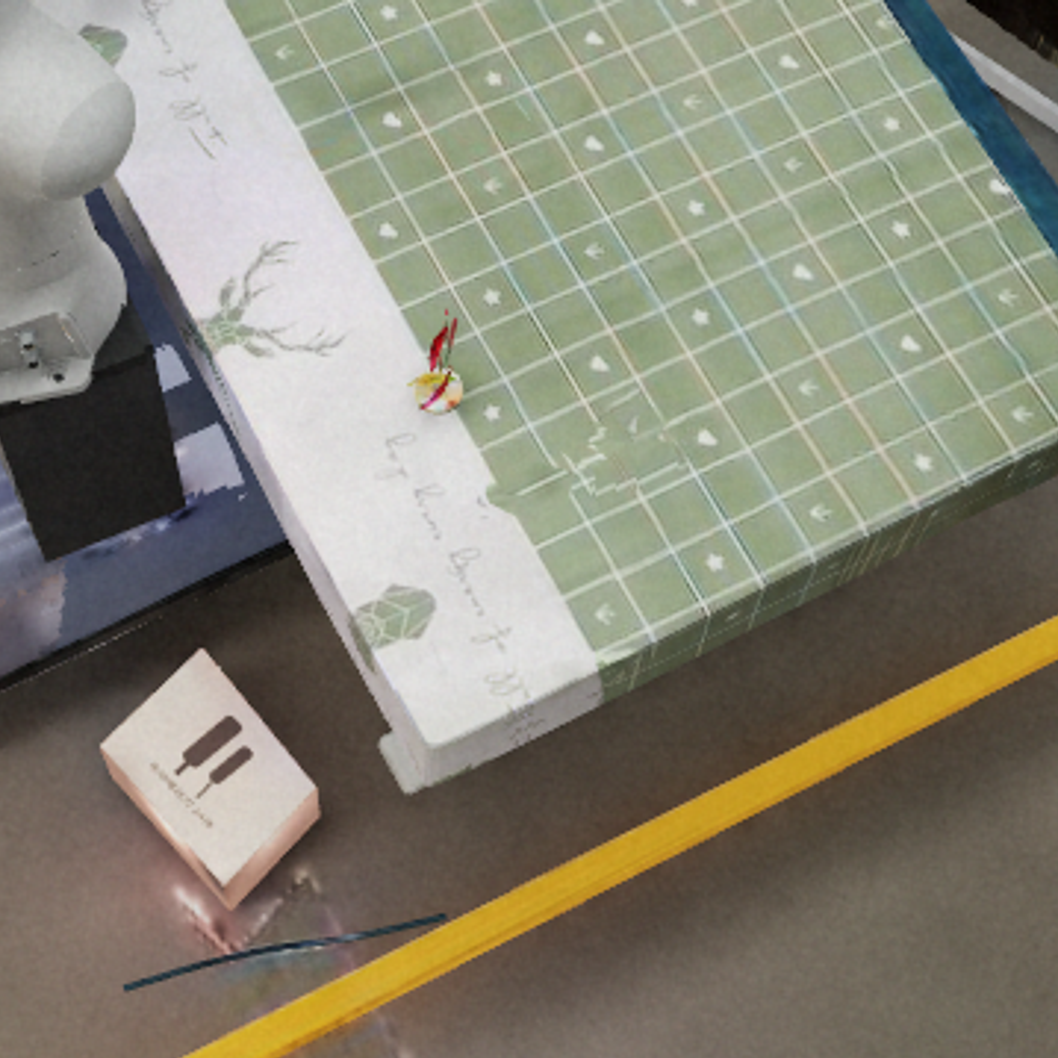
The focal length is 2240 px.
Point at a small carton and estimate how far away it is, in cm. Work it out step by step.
Location: (228, 808)
Edge pixels: (147, 701), (282, 855)
Size in pixels = √((282 - 147)² + (855 - 701)²) = 205 px
Actual size ≈ 21.6 cm
Distance from the camera = focal length · actual size / size in pixels = 2240 · 21.6 / 205 = 236.0 cm
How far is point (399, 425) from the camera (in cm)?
181.6
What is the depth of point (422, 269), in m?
1.87
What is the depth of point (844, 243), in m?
1.93
